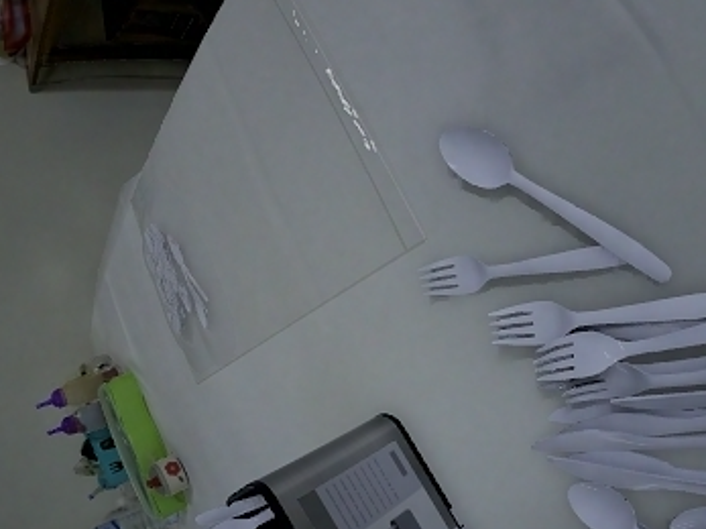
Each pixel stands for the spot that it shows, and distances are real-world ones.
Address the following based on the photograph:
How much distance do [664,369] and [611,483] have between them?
82 mm

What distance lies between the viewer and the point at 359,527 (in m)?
0.292

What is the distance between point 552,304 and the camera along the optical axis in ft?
0.818

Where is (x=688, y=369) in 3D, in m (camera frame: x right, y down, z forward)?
(0.167, 0.045, 0.198)

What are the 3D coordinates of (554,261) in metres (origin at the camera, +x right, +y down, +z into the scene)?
(0.107, -0.004, 0.247)

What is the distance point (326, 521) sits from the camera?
0.284m

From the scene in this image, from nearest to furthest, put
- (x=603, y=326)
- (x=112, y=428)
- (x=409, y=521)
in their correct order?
(x=603, y=326) < (x=409, y=521) < (x=112, y=428)

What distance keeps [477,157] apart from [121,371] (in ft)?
3.038

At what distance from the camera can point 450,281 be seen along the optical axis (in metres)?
0.306

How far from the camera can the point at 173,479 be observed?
762mm

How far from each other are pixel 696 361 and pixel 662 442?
0.167ft

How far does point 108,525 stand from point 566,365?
0.988 meters

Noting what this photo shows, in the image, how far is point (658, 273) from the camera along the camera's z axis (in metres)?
0.209

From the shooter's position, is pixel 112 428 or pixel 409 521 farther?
pixel 112 428

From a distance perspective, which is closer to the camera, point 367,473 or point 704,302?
point 704,302

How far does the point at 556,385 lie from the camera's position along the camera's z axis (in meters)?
0.260

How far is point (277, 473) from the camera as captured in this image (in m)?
0.299
